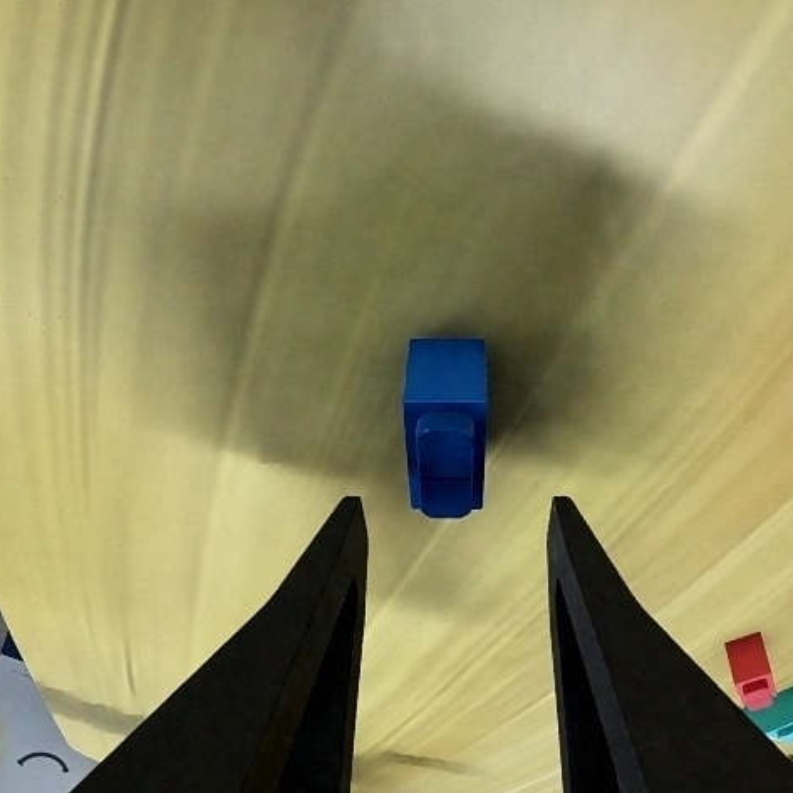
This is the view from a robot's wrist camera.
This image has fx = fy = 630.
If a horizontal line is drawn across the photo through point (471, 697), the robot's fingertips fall above it.
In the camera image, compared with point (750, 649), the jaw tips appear higher.
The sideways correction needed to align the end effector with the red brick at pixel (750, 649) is 4.5 inches right.
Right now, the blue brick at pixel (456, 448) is 0.6 inches from the gripper tips.
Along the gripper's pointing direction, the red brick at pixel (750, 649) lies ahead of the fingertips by 1.0 inches.
